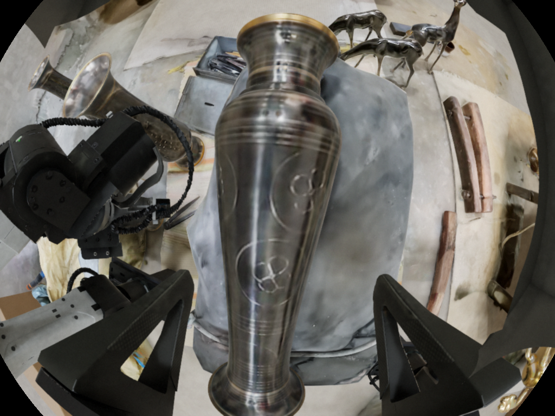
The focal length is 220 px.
please estimate depth for the point at (239,338)
Measure in m.
Answer:
Estimated at 0.146 metres.
From the camera's point of view, how much farther is the reddish-brown wooden stick at pixel (445,270) than the dark metal vase at pixel (281,121)? Measure in m.
Answer:
The gap is 0.296 metres.
distance the dark metal vase at pixel (281,121) and the reddish-brown wooden stick at pixel (445,270)
Measure in m.
Answer:
Straight line: 0.548 metres.
Would you say the point at (252,306) sits under 0.3 metres away from the camera? Write 1 for yes and 0 for no.
Answer:
1
By how much does the camera's distance to the point at (421,17) exceed its distance to the point at (302,130)? Measure in m.
Answer:
0.362 metres.
how far apart the point at (353,307) and the black metal deer figurine at pixel (419,32)
Measure in m.
Answer:
Looks like 0.617 metres.
Please report the distance between the lens and the point at (353,307). Measure in m.
Answer:
Roughly 0.201 metres.
